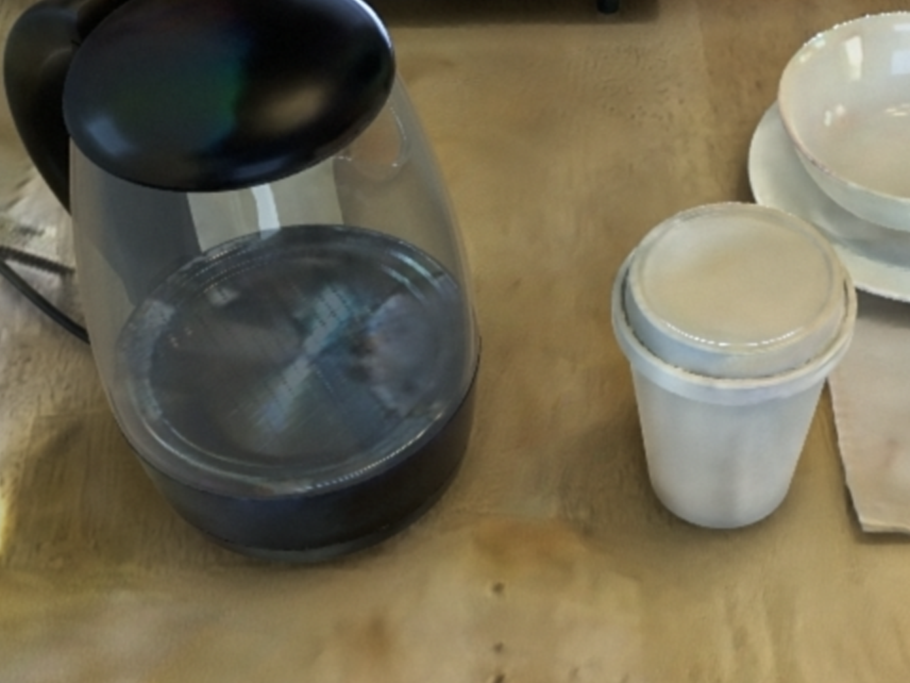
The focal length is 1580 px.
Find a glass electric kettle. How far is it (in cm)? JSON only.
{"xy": [335, 208], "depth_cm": 53.2}
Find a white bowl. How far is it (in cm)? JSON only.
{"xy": [909, 106], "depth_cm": 78.5}
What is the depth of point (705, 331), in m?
0.564
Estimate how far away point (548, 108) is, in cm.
82.9
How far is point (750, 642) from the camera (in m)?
0.620
